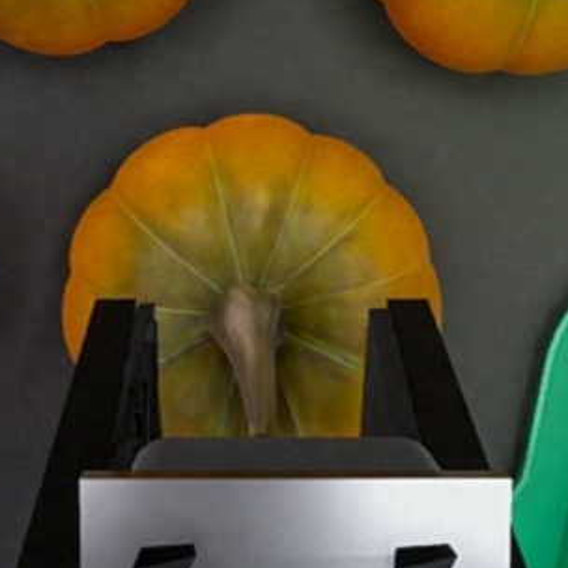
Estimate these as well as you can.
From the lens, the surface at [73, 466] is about 13.0cm away.
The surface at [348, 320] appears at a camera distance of 20.8cm.
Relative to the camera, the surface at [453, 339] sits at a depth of 26.3cm.
